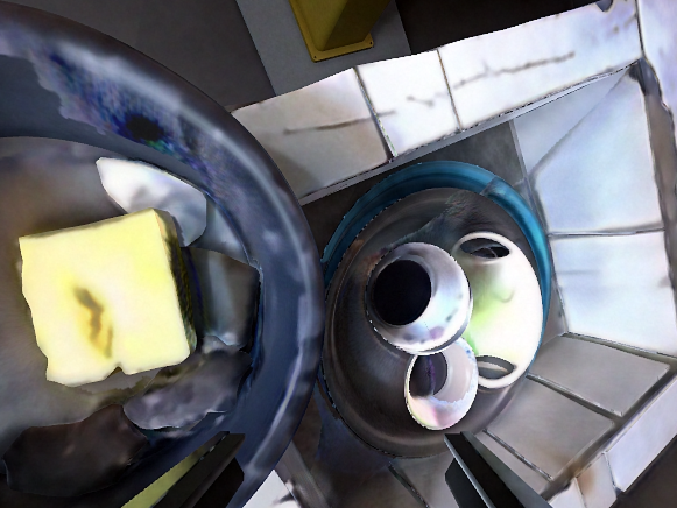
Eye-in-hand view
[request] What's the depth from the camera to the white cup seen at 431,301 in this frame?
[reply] About 47.7 centimeters.
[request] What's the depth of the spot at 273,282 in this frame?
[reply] About 20.0 centimeters.
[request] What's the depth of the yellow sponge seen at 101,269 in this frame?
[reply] About 18.3 centimeters.
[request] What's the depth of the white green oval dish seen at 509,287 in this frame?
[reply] About 48.1 centimeters.
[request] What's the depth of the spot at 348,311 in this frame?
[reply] About 47.3 centimeters.
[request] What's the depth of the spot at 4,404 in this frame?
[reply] About 17.7 centimeters.
